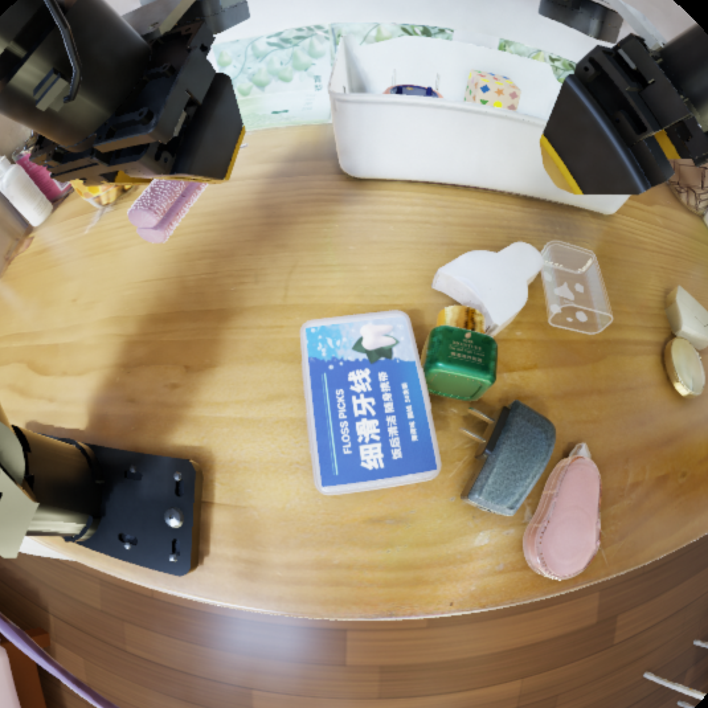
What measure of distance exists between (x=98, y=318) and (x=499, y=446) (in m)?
0.306

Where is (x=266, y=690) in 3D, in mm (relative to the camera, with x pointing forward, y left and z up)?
(594, 242, -955)

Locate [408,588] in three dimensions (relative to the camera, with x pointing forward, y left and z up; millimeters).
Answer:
(151, -30, -127)

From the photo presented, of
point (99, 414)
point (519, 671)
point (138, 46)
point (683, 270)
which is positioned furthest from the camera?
point (519, 671)

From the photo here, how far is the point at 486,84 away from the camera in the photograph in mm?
295

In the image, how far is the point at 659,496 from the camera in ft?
0.528

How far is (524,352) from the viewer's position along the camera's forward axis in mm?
209

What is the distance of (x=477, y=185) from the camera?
0.895 ft

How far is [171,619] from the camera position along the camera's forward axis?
0.673 metres

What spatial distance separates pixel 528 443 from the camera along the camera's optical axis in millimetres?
157

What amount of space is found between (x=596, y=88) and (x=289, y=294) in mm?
221

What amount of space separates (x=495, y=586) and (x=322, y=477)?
12.3cm

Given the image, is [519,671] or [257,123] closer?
[257,123]

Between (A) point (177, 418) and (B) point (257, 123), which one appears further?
(B) point (257, 123)

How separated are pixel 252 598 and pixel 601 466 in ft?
0.763

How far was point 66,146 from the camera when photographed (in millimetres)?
84

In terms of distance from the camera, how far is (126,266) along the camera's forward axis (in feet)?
0.810
